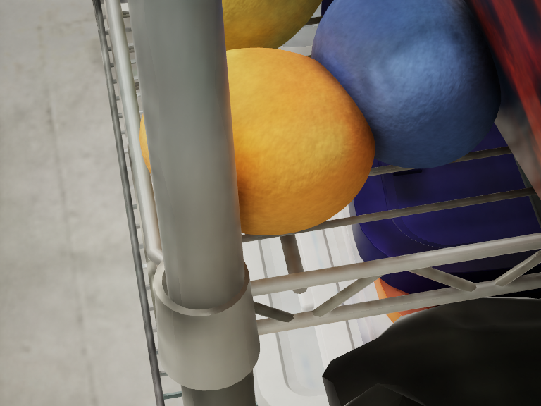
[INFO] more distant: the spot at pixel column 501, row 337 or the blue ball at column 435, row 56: The spot at pixel column 501, row 337.
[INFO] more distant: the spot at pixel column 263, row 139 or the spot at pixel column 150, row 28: The spot at pixel column 263, row 139.
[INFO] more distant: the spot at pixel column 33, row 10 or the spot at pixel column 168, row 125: The spot at pixel column 33, row 10.
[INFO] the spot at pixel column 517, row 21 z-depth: 50.1 centimeters.
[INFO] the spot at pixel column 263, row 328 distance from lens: 56.1 centimeters.
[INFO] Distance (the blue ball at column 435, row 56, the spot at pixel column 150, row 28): 11.7 centimeters.
